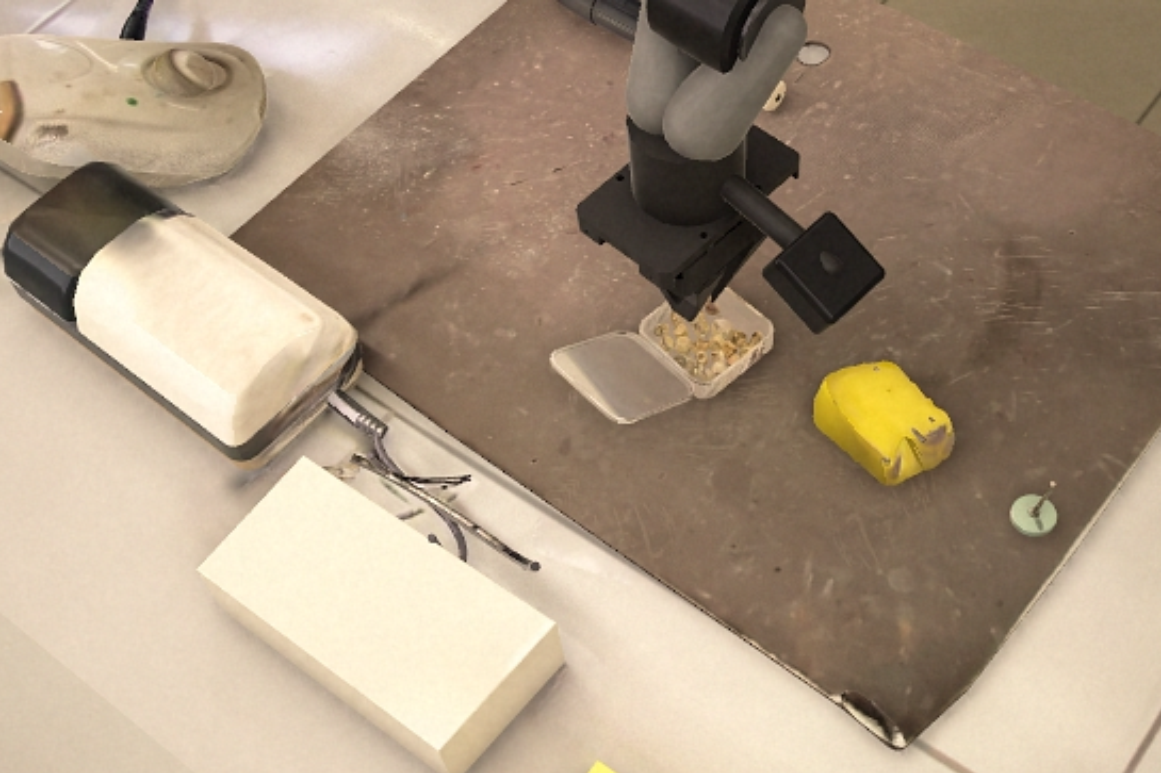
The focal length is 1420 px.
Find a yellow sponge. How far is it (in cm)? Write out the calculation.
Location: (870, 431)
Edge pixels: (834, 372), (929, 468)
Apparent size = √((929 - 834)² + (468 - 372)²) = 135 px
Actual size ≈ 7.1 cm
Depth = focal length × actual size / apparent size = 1420 × 7.1 / 135 = 74.7 cm
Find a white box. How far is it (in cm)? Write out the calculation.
Location: (476, 667)
Edge pixels: (251, 512), (517, 713)
Apparent size = √((517 - 251)² + (713 - 512)²) = 333 px
Actual size ≈ 16.9 cm
Depth = focal length × actual size / apparent size = 1420 × 16.9 / 333 = 72.1 cm
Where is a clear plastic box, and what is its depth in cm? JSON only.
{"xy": [623, 377], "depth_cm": 76.8}
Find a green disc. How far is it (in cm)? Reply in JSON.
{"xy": [1025, 520], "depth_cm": 72.8}
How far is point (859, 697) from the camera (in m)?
0.684
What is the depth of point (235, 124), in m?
0.894
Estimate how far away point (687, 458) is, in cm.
76.9
